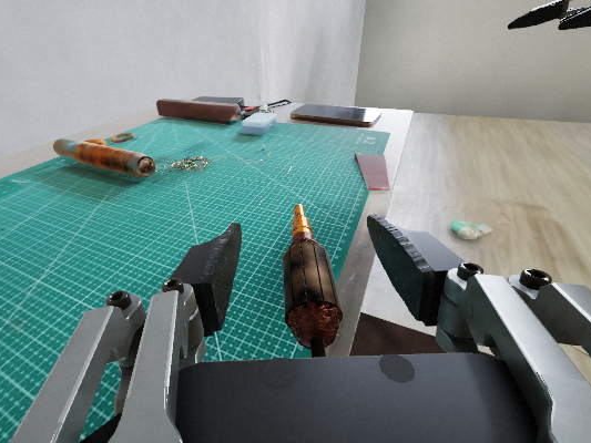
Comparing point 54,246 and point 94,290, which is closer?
point 94,290

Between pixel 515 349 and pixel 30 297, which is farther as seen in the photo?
pixel 30 297

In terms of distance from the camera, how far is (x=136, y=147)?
16.17 inches

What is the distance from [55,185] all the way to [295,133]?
0.341 meters

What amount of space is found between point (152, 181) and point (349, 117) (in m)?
0.339

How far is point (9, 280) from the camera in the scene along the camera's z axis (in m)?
0.192

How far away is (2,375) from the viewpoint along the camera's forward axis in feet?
0.451

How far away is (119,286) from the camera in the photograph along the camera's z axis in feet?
0.617

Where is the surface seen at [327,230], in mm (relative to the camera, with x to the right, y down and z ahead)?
(27, 8, 239)

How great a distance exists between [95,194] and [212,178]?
0.437ft

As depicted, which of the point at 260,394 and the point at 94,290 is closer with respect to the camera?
the point at 260,394

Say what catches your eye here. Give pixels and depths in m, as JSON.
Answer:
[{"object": "black phone", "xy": [347, 117], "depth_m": 0.477}, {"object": "rotor", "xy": [304, 261], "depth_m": 0.164}, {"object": "copper-wound tube", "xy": [104, 161], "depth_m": 0.324}, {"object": "pale blue earbud case", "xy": [262, 126], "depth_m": 0.438}, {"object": "long reddish-brown bar", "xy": [233, 112], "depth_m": 0.486}]

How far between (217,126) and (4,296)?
389mm

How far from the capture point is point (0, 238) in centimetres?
23.2

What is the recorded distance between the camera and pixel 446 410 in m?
0.041

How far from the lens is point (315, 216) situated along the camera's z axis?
25.6cm

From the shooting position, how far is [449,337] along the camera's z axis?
0.077 m

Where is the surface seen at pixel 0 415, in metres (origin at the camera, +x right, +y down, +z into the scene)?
(-0.146, 0.096, 0.123)
